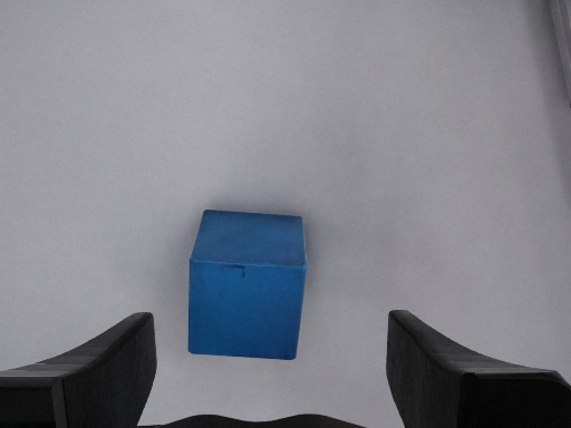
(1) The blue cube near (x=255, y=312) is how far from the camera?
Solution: It's 9.5 in away.
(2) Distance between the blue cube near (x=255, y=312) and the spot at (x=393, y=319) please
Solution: Roughly 3.3 in.
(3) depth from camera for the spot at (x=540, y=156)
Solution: I'd say 10.4 in.
